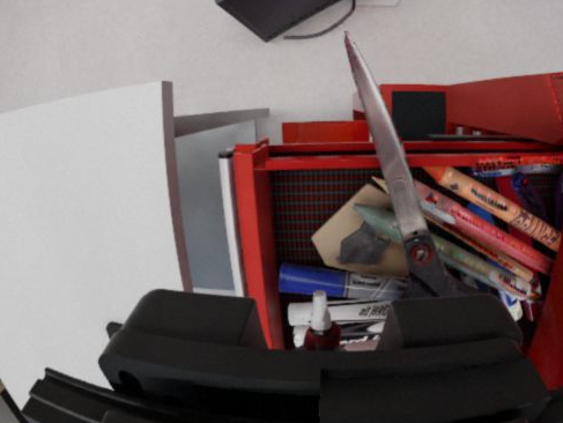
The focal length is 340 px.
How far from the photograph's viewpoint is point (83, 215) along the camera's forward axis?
0.287 meters

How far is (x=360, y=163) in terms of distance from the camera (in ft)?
0.496

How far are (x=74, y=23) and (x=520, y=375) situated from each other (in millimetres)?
1641

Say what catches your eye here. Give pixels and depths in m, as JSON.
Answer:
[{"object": "light green marker", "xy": [472, 266], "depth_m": 0.168}, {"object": "orange crayon marker", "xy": [454, 177], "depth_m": 0.158}, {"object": "marker pen", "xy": [304, 276], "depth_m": 0.190}, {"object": "pinkish red marker", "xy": [481, 228], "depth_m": 0.159}, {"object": "dark blue pen", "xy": [526, 193], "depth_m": 0.149}]

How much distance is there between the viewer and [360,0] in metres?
0.936

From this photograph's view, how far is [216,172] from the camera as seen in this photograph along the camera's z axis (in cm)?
96.9

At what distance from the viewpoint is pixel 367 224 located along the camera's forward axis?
0.611 ft

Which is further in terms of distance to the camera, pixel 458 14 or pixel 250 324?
pixel 458 14

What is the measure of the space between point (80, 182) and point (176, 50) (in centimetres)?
99.8

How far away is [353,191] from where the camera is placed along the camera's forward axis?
0.189 m

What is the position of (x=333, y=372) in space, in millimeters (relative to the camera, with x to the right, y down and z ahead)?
(6, 20, 37)

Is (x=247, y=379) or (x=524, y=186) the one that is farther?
(x=524, y=186)

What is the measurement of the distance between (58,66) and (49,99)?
0.159 metres

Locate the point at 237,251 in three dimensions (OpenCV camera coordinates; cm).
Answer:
(-2.3, 2.1, 17.7)

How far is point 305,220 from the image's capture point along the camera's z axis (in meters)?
0.199

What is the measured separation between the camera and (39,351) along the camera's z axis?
38.5cm

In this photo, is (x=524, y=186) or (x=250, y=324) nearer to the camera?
(x=250, y=324)

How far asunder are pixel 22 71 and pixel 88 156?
1.584 metres
